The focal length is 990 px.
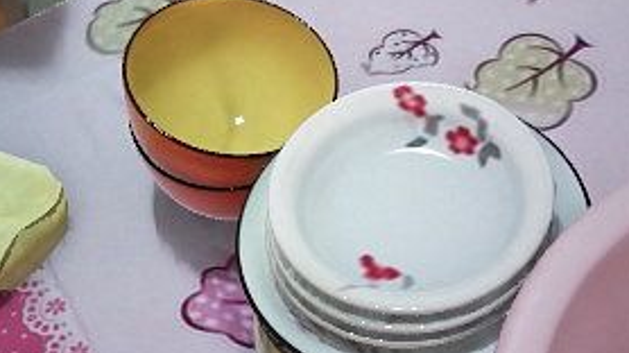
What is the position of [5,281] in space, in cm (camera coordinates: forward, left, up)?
(60.2, 19.1, -6.5)

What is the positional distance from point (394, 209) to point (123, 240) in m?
0.214

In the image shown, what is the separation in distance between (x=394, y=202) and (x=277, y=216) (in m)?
0.062

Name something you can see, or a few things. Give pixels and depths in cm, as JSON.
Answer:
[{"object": "orange bowl", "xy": [184, 75], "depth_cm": 63.8}]

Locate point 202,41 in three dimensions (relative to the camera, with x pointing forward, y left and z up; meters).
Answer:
(0.639, 0.073, 0.088)

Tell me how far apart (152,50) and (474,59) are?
0.228 metres

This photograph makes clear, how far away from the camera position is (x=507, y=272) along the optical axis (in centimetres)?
44.9

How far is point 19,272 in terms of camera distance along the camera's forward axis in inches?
23.95

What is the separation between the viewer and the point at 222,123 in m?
0.643

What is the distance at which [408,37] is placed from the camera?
28.24 inches

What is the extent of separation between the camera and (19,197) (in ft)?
2.085

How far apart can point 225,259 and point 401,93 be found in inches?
6.64

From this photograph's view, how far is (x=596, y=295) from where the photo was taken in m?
0.453

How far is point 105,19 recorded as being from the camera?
0.769 metres

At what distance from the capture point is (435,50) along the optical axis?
706 mm
